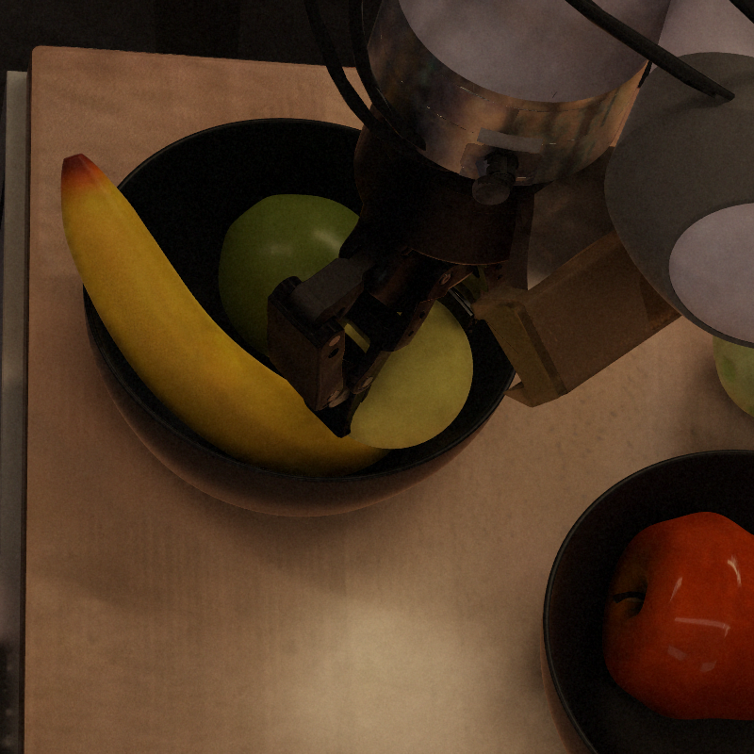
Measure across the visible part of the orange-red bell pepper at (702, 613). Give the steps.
Physical size ≈ 7.6 cm
Opposite edges: (702, 512), (702, 719)
Size in the image = 719 − 512 = 207 px
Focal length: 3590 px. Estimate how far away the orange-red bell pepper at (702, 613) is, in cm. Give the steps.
Distance = focal length × physical size ÷ size in the image = 3590 × 7.6 ÷ 207 = 131.8 cm
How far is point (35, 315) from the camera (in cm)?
142.5
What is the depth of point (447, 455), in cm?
133.9
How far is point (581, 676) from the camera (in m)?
1.35
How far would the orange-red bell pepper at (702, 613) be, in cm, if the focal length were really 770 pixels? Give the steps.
Distance = focal length × physical size ÷ size in the image = 770 × 7.6 ÷ 207 = 28.3 cm
